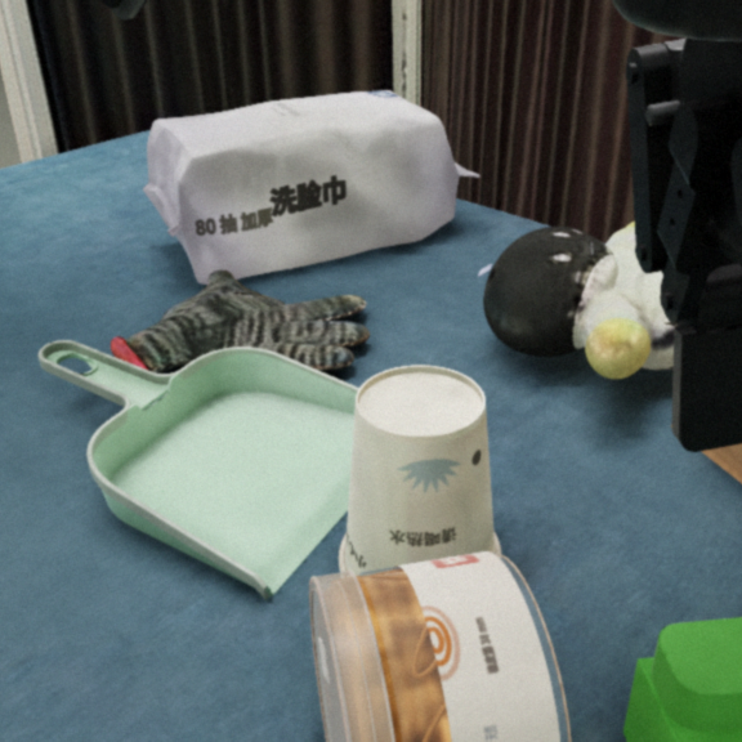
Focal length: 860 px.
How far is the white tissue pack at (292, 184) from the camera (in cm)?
65.3
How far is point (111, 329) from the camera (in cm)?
58.0
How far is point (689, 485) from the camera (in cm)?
42.2
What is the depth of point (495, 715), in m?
0.234
